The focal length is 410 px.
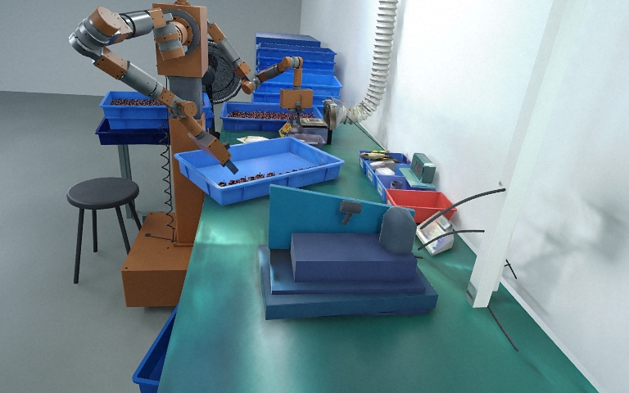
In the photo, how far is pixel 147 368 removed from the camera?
4.257ft

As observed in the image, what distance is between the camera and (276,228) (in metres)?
1.017

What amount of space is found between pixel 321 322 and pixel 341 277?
0.362 feet

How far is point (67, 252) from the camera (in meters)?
2.326

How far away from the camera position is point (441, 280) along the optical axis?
3.578 feet

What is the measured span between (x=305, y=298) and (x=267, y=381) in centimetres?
20.1

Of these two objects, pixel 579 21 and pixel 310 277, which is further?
pixel 310 277

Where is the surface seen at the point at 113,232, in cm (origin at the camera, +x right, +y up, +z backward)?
(-127.2, -22.5, -256.3)

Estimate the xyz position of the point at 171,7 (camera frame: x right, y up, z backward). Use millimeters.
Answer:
(-533, 704, -1511)

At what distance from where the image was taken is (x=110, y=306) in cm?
195.8

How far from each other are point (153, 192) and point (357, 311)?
101.65 inches

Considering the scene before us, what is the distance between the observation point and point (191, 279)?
100.6 cm

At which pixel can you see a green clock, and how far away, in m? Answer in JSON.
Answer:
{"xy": [425, 164], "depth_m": 1.495}

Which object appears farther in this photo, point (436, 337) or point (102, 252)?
point (102, 252)

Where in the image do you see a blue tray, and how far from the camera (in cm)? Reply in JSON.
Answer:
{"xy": [124, 122], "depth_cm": 220.4}

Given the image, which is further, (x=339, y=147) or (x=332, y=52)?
(x=332, y=52)

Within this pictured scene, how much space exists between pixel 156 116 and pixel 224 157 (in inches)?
43.17

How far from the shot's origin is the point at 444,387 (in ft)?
2.537

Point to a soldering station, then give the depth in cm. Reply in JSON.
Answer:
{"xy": [328, 120], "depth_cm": 206.6}

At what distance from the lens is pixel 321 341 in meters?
0.854
